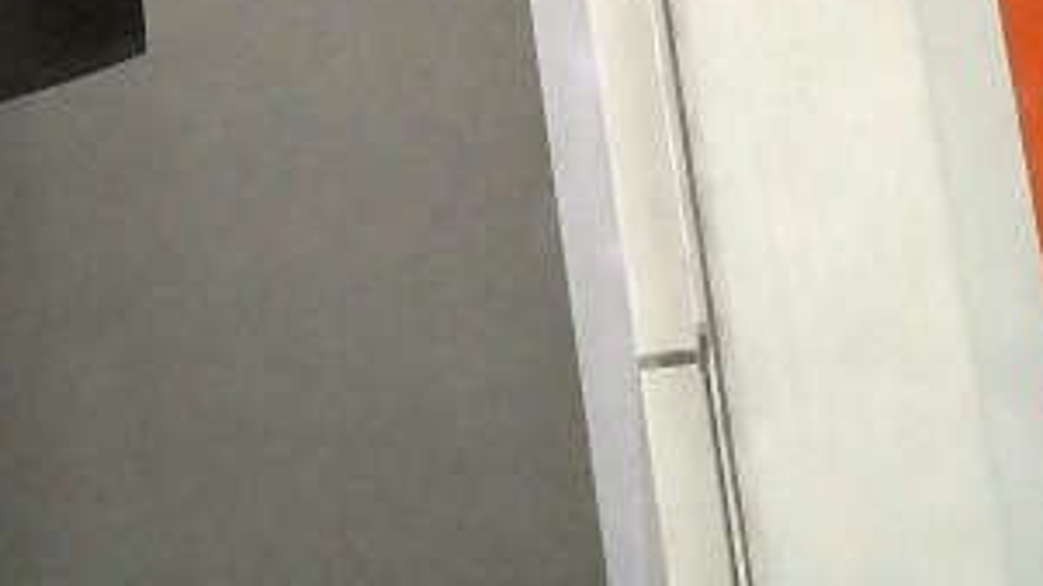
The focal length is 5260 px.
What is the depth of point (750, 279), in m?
0.62
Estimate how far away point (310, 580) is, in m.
1.49
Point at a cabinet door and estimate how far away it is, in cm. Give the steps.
Location: (684, 421)
Edges: (645, 479), (720, 474)
Size in the image = √((720 − 645)² + (479 − 474)²) = 75 px
Actual size ≈ 1.3 cm
Depth = focal length × actual size / size in the image = 5260 × 1.3 / 75 = 91.2 cm
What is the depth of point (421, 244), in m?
1.53
